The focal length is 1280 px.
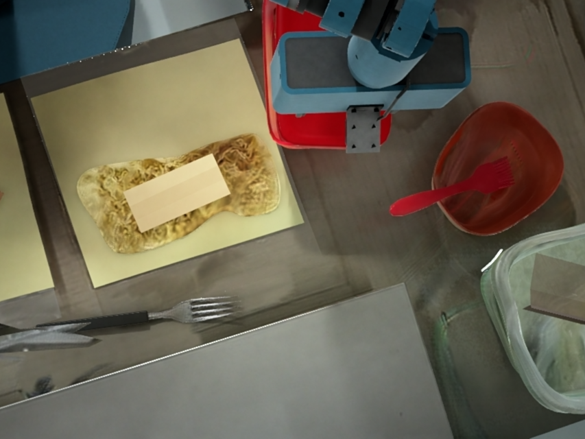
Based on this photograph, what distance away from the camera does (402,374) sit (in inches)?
47.07

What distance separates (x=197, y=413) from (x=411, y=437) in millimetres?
200

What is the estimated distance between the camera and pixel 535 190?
4.505 ft

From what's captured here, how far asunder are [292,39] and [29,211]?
0.494 m

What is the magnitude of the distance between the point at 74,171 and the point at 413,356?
0.413m

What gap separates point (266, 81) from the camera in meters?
1.257

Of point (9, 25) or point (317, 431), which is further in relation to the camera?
point (9, 25)

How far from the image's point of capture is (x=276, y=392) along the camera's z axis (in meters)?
1.181

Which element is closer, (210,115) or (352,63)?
(352,63)

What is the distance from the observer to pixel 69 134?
4.423 ft

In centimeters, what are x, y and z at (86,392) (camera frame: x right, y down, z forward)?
(-18.7, 15.7, 116.1)

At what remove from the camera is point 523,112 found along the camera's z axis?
1345 millimetres

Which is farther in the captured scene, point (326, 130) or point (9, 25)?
point (9, 25)

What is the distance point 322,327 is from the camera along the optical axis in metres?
1.191

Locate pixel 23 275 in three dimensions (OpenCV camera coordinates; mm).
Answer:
(-279, 58, 1329)

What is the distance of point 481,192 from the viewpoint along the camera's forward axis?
1392mm

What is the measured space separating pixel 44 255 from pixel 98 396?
227 millimetres
